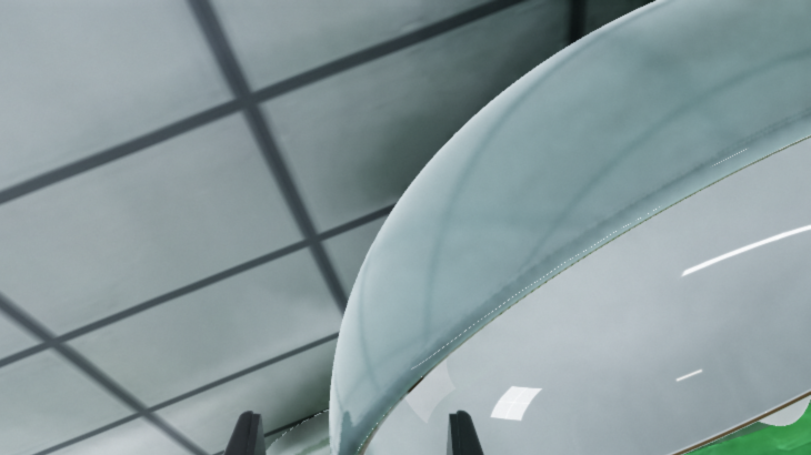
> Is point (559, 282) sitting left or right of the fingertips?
Right.
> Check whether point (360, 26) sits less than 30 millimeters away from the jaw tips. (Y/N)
N.
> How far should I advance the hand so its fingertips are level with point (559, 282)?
47 millimeters.
